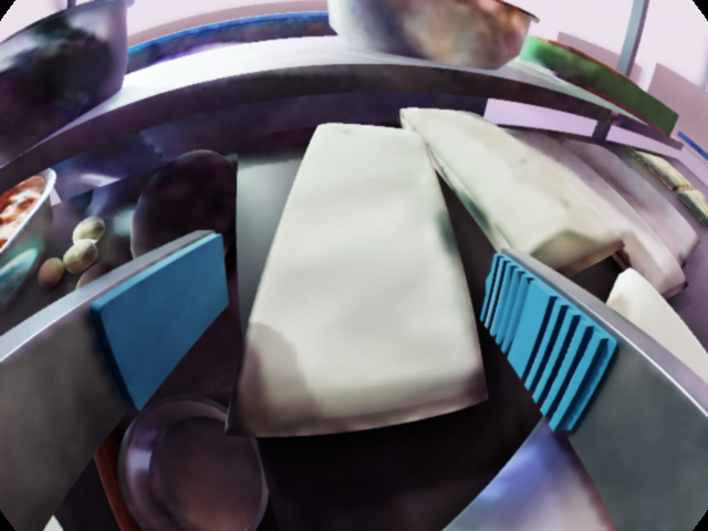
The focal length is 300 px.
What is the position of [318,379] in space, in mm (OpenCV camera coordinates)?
(-9, 28, 68)

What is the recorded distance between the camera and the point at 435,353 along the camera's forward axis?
2.91 inches

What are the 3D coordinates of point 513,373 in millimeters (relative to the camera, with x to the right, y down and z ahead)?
(55, 37, 87)

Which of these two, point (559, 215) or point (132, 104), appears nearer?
point (559, 215)

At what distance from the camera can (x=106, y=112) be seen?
14.9 cm

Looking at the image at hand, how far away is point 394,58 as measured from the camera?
8.89 inches

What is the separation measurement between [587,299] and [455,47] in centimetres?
26.4

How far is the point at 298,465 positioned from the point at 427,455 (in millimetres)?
36

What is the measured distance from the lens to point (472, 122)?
0.604 feet

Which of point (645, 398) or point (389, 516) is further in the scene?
point (389, 516)

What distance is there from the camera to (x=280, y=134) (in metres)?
0.20

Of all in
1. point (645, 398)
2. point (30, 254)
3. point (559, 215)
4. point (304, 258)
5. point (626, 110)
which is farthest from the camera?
point (626, 110)

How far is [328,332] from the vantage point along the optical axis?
76 mm

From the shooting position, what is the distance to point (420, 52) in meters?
0.22

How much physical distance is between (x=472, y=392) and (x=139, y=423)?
207 millimetres

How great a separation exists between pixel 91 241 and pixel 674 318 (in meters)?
0.57

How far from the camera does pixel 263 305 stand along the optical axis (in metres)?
0.08
